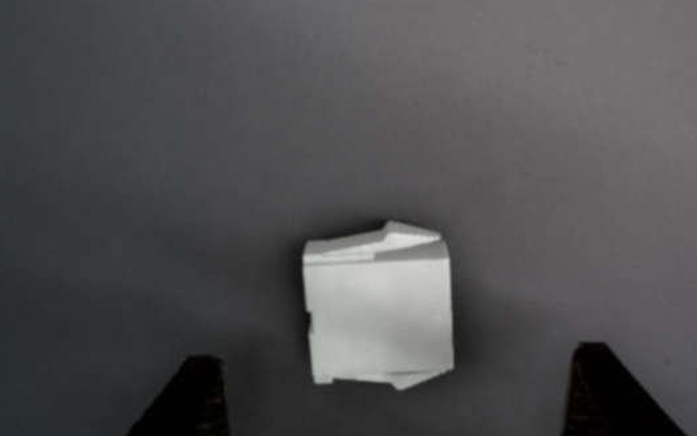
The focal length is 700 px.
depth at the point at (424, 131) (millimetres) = 127
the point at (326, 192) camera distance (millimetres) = 131
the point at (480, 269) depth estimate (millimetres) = 135
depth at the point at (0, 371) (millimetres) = 146
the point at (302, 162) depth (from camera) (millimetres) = 130
